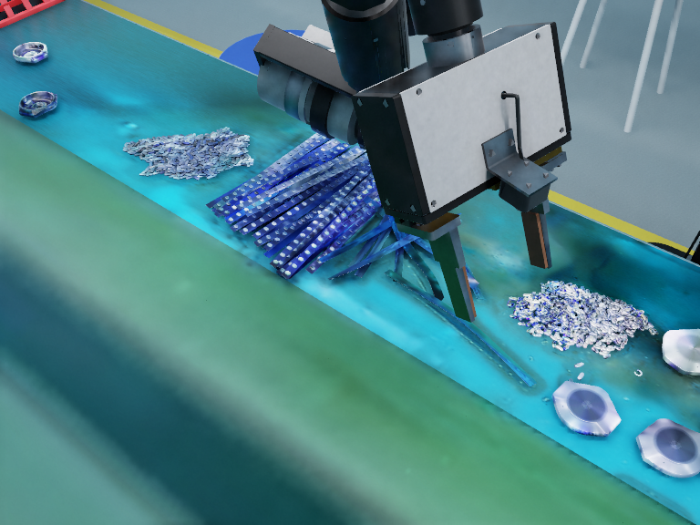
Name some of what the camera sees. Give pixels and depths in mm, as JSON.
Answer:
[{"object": "long thin strip", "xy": [521, 375], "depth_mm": 610}, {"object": "small oval dish", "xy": [40, 99], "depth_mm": 938}, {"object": "dark strip", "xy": [437, 293], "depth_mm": 681}]

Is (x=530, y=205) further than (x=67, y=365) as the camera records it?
No

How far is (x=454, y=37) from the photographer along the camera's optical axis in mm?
412

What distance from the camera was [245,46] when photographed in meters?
1.642

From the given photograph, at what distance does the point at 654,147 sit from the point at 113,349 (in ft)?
6.260

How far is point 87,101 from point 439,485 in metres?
0.710

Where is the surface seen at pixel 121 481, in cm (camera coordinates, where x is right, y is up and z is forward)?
(-18.5, -17.8, 55.1)

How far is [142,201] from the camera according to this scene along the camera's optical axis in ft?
2.602

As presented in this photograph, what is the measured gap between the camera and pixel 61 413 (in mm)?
597

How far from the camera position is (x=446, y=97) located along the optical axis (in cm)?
40.9

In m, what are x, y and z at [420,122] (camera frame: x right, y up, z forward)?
(0.042, 0.083, 0.403)

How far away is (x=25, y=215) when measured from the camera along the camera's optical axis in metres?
0.780

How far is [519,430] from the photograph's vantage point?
577mm

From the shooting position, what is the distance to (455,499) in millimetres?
536

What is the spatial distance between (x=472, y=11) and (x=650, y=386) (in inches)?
14.90

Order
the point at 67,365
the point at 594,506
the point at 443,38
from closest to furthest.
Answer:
the point at 443,38, the point at 594,506, the point at 67,365

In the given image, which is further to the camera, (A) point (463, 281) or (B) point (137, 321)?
(B) point (137, 321)

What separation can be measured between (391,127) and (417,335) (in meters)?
0.289
